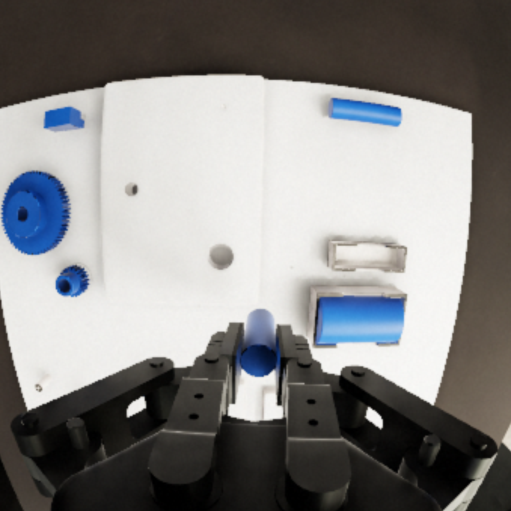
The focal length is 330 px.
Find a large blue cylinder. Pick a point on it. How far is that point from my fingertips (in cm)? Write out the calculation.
Where the fingertips would meet: pixel (259, 348), depth ~ 15.1 cm
Large blue cylinder: pixel (374, 312), depth ~ 20.6 cm
Forward = object depth - fingertip depth = 20.6 - 15.1 = 5.5 cm
Right of the fingertips ~ 7.6 cm
Down from the fingertips ~ -1.1 cm
Total distance = sqrt(forward**2 + right**2 + down**2) = sqrt(5.5**2 + 7.6**2 + (-1.1)**2) = 9.4 cm
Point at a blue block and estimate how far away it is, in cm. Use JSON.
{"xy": [52, 121], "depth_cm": 17.4}
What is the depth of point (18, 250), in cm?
21.0
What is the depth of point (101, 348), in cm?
24.0
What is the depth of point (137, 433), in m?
0.10
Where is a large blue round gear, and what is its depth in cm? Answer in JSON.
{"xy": [24, 223], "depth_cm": 19.5}
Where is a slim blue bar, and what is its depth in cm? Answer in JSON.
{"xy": [370, 116], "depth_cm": 19.2}
